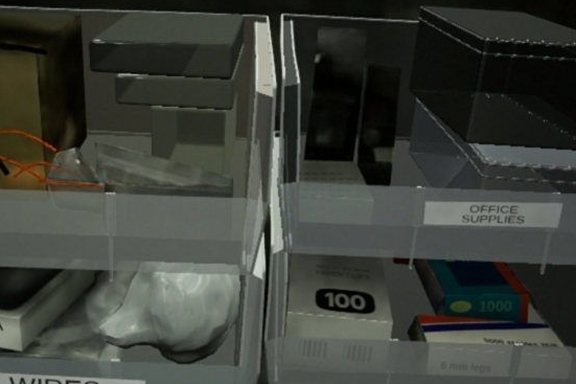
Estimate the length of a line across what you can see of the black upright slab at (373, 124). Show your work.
Actual size ≈ 3.0 cm
Edges: (359, 123), (395, 127)
Apparent size = √((395 - 359)² + (127 - 123)²) = 36 px
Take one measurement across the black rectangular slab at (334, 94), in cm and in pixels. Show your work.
Actual size ≈ 4.1 cm
Edges: (311, 92), (360, 97)
Apparent size = √((360 - 311)² + (97 - 92)²) = 49 px
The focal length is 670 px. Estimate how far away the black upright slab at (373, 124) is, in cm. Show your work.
Depth = focal length × actual size / apparent size = 670 × 3.0 / 36 = 55.8 cm
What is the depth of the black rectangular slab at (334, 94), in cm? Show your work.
Depth = focal length × actual size / apparent size = 670 × 4.1 / 49 = 56.1 cm
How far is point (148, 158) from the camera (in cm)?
48.5
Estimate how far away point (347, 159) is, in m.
0.569
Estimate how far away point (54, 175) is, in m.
0.425
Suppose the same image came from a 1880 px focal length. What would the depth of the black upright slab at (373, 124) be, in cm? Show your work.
Depth = focal length × actual size / apparent size = 1880 × 3.0 / 36 = 156.7 cm
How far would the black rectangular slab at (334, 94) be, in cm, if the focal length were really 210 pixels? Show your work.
Depth = focal length × actual size / apparent size = 210 × 4.1 / 49 = 17.6 cm
